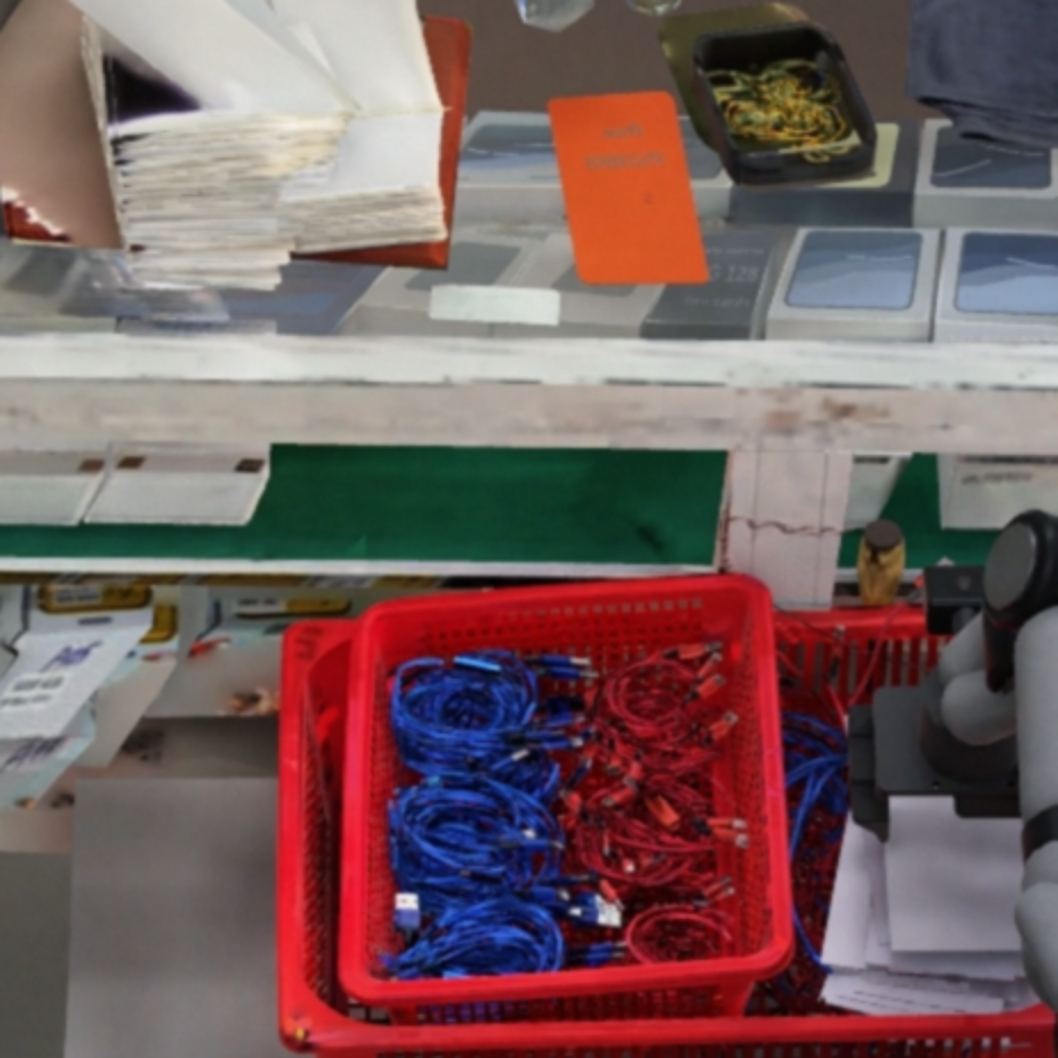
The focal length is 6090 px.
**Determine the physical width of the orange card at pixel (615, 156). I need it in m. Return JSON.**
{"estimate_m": 0.07}

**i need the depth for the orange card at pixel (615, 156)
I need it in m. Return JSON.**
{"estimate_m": 3.45}

